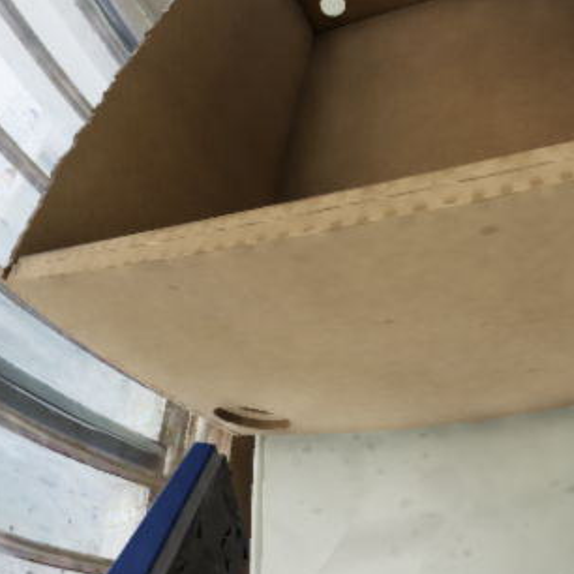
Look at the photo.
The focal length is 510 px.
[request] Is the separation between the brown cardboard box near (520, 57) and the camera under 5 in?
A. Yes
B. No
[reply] B
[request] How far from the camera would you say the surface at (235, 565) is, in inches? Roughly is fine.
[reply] 3 in
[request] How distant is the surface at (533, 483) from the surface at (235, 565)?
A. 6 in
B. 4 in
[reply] B
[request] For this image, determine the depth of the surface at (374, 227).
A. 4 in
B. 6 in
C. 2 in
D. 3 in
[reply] D
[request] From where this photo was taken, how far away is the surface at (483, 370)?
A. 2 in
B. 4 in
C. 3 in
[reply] B
